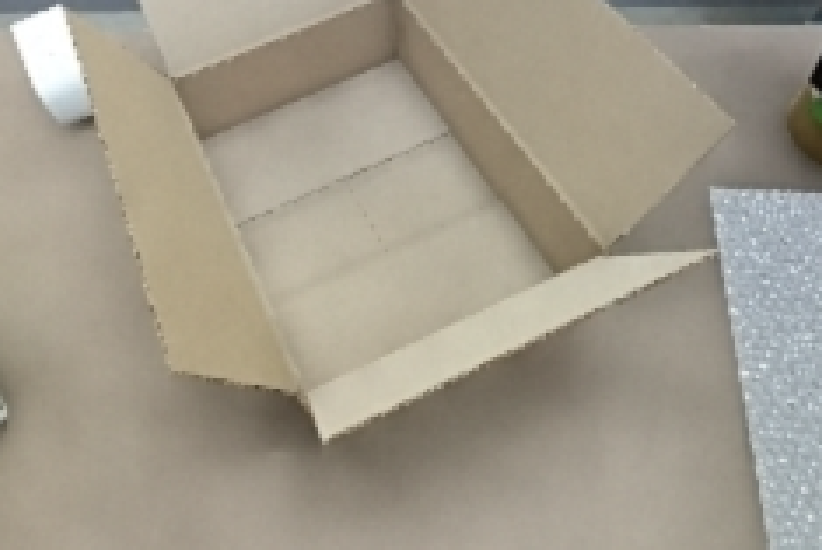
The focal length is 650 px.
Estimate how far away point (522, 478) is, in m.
0.497
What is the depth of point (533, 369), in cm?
53.9
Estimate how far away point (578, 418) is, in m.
0.514
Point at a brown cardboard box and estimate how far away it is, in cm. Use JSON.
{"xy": [407, 246], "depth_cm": 60.3}
